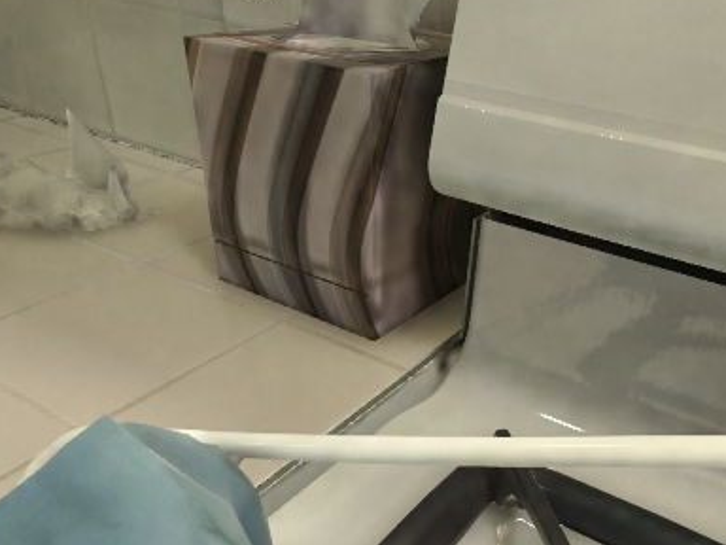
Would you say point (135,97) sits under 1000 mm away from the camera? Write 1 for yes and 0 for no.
1
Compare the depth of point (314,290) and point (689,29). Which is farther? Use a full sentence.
As for point (314,290) and point (689,29), the farther away is point (314,290).
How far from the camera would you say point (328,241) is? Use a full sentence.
The camera is separated from point (328,241) by 351 mm.
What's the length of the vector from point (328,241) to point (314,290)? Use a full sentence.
Measured point to point, point (328,241) and point (314,290) are 32 mm apart.
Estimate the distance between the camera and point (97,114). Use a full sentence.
From the viewpoint of this photo, point (97,114) is 668 mm away.
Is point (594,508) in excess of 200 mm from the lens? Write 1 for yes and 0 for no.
1
